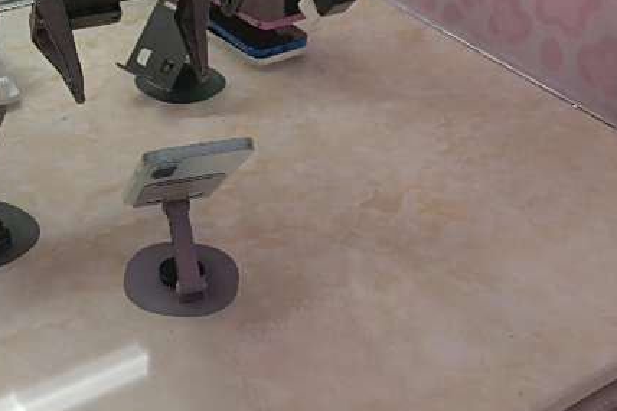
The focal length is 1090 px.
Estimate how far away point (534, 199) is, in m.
0.90
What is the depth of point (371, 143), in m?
0.97
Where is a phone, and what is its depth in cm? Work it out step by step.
Position in the image: (237, 149)
Opposite edges: (130, 179), (244, 160)
Size in the image = sqrt((244 - 130)^2 + (179 - 160)^2) = 116 px
Physical size: about 7.7 cm
Distance from the camera = focal length * physical size / size in the image = 1090 * 7.7 / 116 = 72.4 cm
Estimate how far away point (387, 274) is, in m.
0.81
